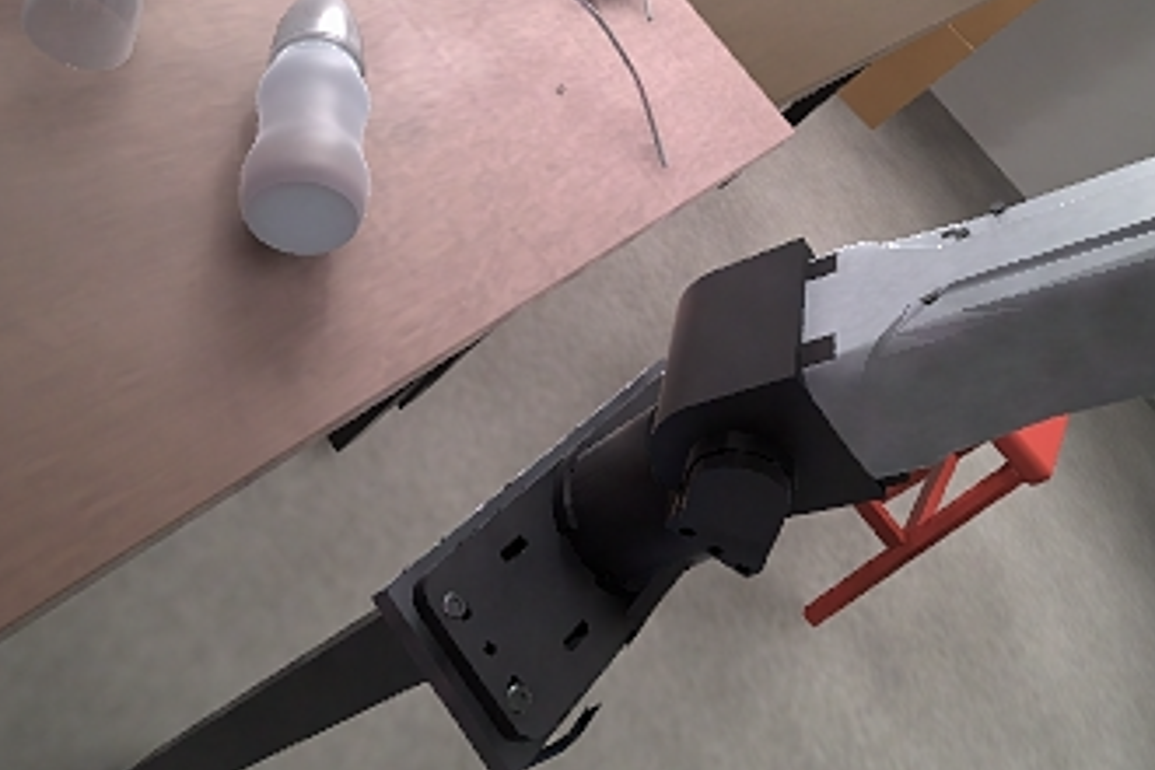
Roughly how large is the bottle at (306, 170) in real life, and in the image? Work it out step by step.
True size ~ 9.8 cm
Opposite edges: (306, 38), (306, 254)
Apparent size = 254 - 38 = 216 px
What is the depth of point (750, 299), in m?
0.32
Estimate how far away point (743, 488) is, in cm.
29.2
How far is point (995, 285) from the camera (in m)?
0.26
